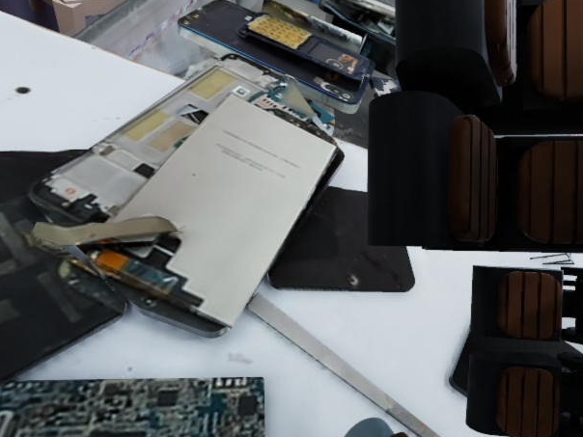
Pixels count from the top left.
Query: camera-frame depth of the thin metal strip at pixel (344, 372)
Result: about 170 mm
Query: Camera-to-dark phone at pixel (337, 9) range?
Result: about 386 mm
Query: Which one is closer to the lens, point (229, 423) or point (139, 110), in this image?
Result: point (229, 423)
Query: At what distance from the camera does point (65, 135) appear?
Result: about 243 mm
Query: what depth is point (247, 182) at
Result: about 211 mm
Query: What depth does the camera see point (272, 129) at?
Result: about 239 mm
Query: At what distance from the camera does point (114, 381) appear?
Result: about 158 mm
